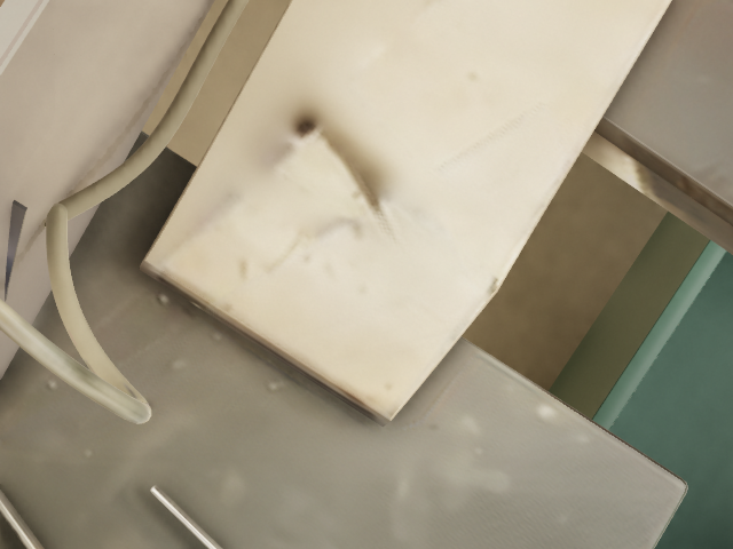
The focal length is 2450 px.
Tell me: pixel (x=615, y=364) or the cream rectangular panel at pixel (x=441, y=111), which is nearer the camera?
cream rectangular panel at pixel (x=441, y=111)
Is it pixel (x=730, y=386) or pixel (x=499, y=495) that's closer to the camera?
pixel (x=499, y=495)
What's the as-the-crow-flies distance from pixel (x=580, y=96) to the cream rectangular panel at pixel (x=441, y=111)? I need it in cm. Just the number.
5.3
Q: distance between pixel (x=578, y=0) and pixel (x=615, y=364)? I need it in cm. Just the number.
56.4
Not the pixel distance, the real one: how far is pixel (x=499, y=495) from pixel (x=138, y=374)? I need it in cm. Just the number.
13.6
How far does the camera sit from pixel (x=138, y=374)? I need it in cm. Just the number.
86.2
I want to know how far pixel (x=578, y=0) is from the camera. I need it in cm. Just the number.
90.7
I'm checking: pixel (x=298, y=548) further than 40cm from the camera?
yep
